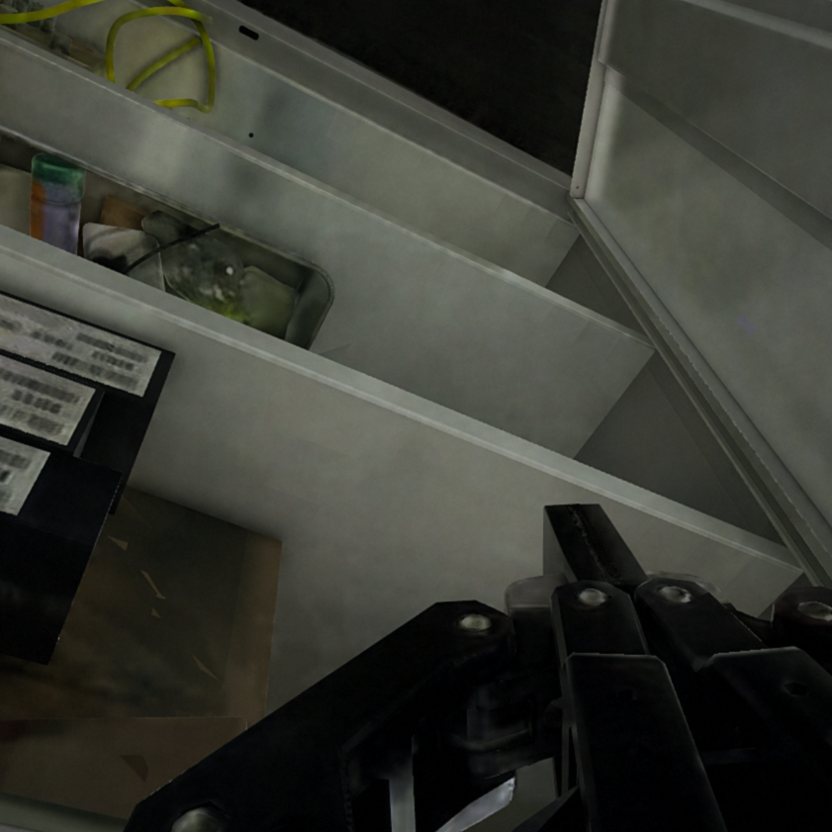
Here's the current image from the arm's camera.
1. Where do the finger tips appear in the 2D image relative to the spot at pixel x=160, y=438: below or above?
Below.
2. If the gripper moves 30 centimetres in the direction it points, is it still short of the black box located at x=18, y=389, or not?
No.
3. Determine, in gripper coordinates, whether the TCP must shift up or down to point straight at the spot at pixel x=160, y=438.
Down.
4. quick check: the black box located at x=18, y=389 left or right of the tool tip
Left.
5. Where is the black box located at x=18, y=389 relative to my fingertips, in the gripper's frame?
Left: 20.0 centimetres / down: 1.2 centimetres / forward: 18.5 centimetres.
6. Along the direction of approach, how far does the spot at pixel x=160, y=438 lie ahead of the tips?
28.4 centimetres.
